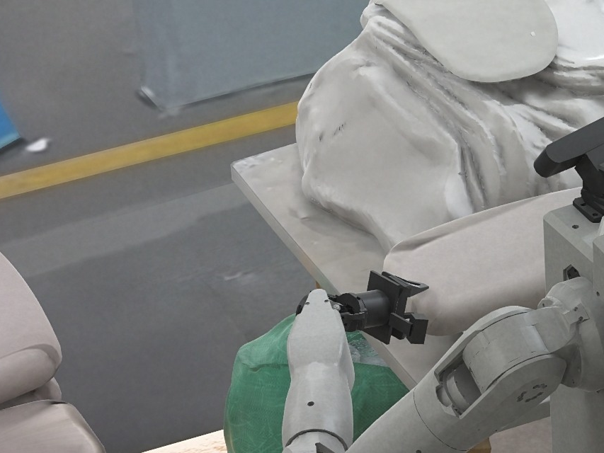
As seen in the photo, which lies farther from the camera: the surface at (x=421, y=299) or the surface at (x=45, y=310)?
the surface at (x=45, y=310)
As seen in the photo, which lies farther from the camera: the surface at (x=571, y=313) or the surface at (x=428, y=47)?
the surface at (x=428, y=47)
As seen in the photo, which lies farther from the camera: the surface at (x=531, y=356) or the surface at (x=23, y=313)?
the surface at (x=23, y=313)
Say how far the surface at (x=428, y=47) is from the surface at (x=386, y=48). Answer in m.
0.10 m
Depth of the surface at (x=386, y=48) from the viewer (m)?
4.85 m
